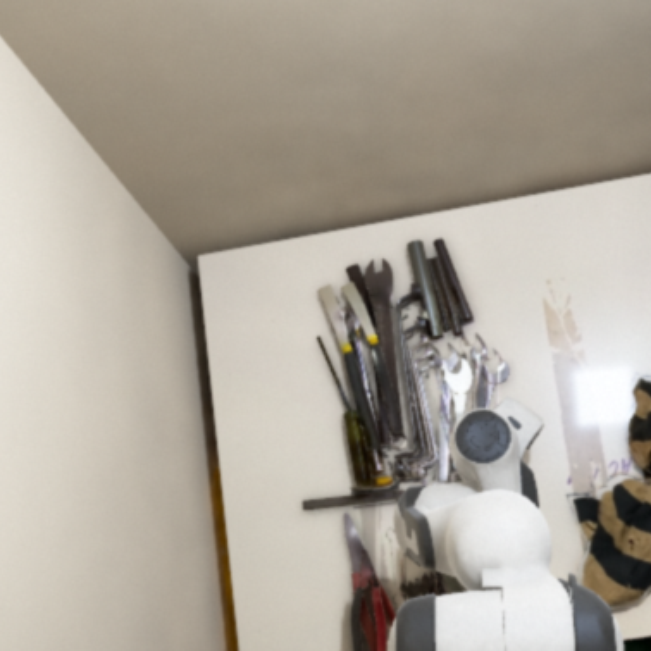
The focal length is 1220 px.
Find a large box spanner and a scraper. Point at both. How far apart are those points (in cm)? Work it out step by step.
Large box spanner: pixel (429, 310), depth ≈ 188.6 cm
Scraper: pixel (355, 297), depth ≈ 192.2 cm
Offset in the image plane ≈ 11.6 cm
Depth offset = 192.2 - 188.6 = 3.6 cm
Straight-line distance = √(offset in the image plane² + depth offset²) = √(11.6² + 3.6²) = 12.1 cm
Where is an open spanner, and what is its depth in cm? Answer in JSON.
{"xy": [481, 398], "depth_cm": 185.2}
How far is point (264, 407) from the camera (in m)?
1.910
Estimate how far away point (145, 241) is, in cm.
181.1
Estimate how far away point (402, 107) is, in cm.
162.4
